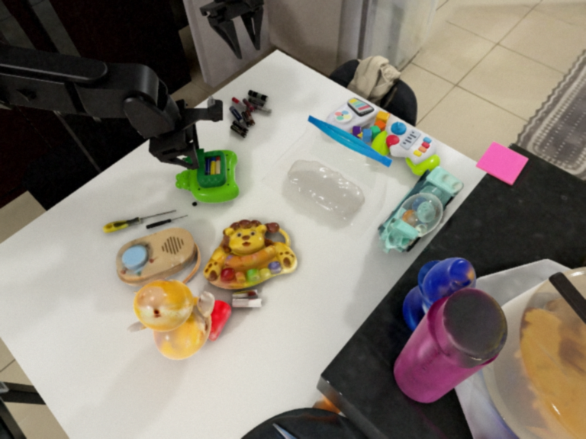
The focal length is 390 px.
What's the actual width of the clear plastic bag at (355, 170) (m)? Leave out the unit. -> 0.22
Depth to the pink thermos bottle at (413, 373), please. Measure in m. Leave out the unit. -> 0.45
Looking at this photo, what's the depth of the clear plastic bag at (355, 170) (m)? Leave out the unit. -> 0.76
